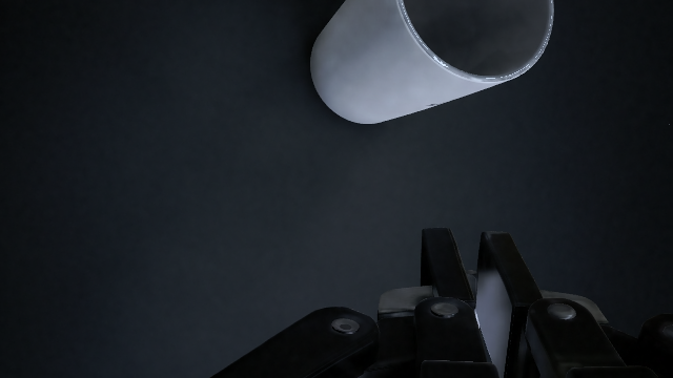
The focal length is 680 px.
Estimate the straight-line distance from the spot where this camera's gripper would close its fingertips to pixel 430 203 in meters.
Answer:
0.26

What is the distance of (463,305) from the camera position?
0.13 m

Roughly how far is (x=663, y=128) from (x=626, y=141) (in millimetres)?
39

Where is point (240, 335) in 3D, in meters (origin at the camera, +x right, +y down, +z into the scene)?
(-0.053, 0.080, 0.375)

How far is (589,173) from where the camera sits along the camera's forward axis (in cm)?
48.2

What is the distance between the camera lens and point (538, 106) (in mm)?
472

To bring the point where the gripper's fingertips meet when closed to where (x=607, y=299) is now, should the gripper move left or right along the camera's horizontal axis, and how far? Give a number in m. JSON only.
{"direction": "right", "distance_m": 0.157}

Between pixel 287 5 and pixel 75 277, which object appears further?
pixel 287 5

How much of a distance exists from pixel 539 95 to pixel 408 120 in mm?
107

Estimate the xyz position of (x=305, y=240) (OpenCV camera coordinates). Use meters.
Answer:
(-0.018, 0.030, 0.396)

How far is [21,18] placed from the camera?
35.3 cm

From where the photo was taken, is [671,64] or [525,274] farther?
[671,64]

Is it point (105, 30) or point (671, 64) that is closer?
point (105, 30)

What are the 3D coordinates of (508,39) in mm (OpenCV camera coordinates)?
(87, -76, 346)

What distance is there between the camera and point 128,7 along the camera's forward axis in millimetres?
374

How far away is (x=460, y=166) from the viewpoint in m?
0.44

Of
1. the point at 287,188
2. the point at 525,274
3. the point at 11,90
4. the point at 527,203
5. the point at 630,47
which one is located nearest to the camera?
the point at 525,274

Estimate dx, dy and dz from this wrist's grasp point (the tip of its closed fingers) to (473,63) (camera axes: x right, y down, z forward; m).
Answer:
(0.043, -0.088, 0.198)

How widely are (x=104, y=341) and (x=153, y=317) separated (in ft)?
0.09

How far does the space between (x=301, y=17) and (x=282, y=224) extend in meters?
0.13

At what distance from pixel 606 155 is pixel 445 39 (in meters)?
0.17

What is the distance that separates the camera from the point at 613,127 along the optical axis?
0.50 meters

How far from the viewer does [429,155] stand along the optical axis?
0.43m

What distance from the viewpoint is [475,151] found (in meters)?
0.45

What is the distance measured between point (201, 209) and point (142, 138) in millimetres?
50

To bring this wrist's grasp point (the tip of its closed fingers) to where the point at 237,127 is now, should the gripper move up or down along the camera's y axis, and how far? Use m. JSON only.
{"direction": "up", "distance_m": 0.055}

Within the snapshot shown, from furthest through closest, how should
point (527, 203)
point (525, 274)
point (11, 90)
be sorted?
point (527, 203) → point (11, 90) → point (525, 274)
